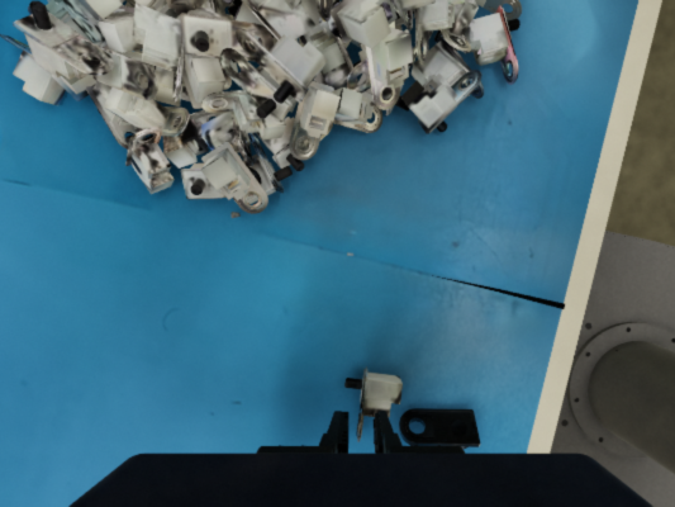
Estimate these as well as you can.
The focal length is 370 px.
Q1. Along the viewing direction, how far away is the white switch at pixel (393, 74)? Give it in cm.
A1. 18.6

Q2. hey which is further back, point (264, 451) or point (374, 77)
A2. point (374, 77)

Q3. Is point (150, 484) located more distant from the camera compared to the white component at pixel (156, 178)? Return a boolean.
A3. false

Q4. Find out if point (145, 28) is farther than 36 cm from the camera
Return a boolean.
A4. false

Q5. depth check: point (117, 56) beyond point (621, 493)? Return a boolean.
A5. true

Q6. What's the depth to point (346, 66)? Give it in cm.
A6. 19.9

